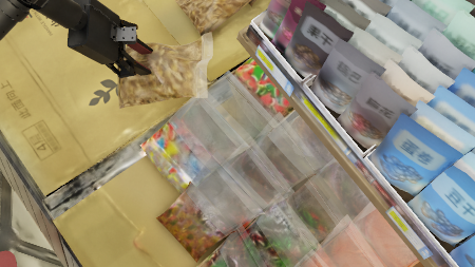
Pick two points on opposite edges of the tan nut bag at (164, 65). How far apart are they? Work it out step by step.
Actual span: about 11.2 cm
Edges: (162, 43), (169, 99)
Span in the image = sqrt((169 - 162)^2 + (99 - 43)^2) = 56 px
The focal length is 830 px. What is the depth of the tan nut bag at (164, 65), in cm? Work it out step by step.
Distance from the camera = focal length * actual span / span in the image = 830 * 11.2 / 56 = 166.0 cm
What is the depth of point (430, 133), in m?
1.212
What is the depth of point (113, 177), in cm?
175.6
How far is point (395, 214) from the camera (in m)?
1.328
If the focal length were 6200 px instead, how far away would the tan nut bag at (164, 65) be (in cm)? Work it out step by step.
Distance from the camera = focal length * actual span / span in the image = 6200 * 11.2 / 56 = 1240.0 cm
